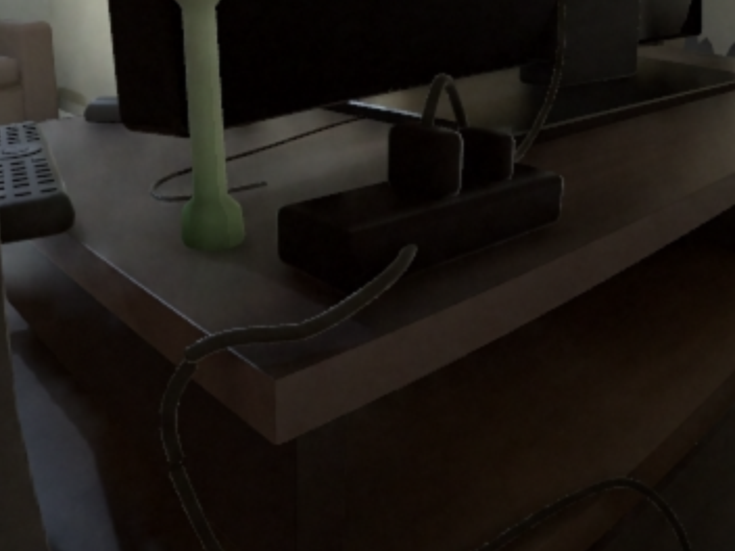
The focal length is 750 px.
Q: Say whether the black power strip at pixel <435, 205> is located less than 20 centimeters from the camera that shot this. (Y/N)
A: N
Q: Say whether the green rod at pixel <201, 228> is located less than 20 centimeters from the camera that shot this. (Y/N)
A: N
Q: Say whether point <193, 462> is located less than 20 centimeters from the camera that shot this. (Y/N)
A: N
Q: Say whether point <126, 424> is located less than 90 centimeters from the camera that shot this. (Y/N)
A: Y
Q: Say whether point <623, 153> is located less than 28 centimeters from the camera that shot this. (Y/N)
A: N
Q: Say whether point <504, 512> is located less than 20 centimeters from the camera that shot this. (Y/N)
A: N
